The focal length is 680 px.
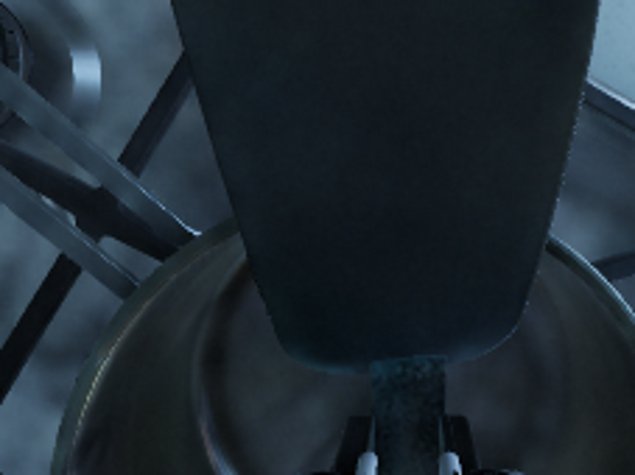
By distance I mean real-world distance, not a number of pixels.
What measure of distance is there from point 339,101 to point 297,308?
5.5cm

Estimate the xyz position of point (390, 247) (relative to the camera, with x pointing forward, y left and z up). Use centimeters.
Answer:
(15.4, -1.8, -0.1)

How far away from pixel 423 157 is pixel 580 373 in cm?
15.7

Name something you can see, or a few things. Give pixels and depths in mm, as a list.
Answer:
- steel pot (135,428): 238 mm
- black spatula (426,210): 147 mm

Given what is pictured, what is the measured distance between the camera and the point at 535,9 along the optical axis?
0.117m

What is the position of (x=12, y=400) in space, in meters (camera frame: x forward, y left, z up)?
(0.393, 0.151, -0.078)

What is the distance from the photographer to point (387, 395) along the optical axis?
0.580ft

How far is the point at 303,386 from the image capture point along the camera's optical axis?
0.292m

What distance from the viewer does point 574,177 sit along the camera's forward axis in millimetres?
332

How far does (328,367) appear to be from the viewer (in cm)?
17.8

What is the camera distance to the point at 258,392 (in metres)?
0.295

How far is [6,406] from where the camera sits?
0.394 meters

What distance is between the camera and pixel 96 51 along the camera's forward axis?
1.180 feet
